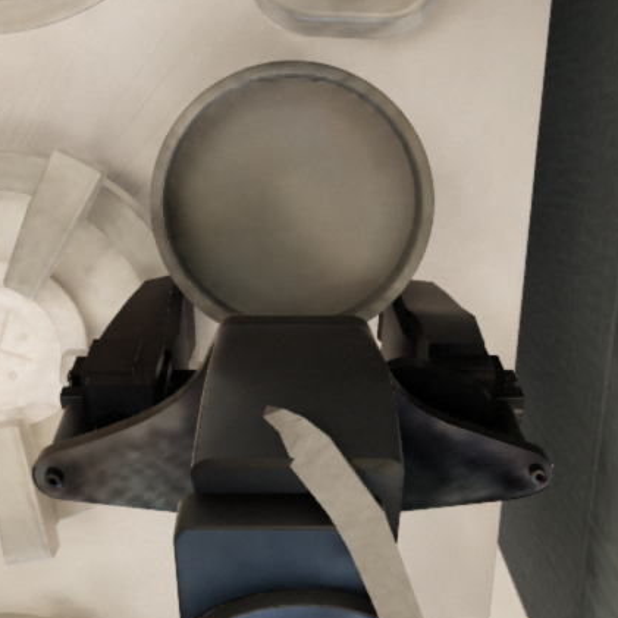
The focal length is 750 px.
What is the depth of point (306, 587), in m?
0.103
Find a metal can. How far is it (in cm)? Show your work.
Pixel: (316, 179)
Edge pixels: (150, 194), (434, 188)
Span in pixels = √((434 - 150)² + (194 - 188)²) = 284 px
True span ≈ 6.4 cm
Depth = focal length × true span / span in pixels = 750 × 6.4 / 284 = 16.9 cm
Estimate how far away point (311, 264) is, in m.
0.181
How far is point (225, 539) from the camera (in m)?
0.098
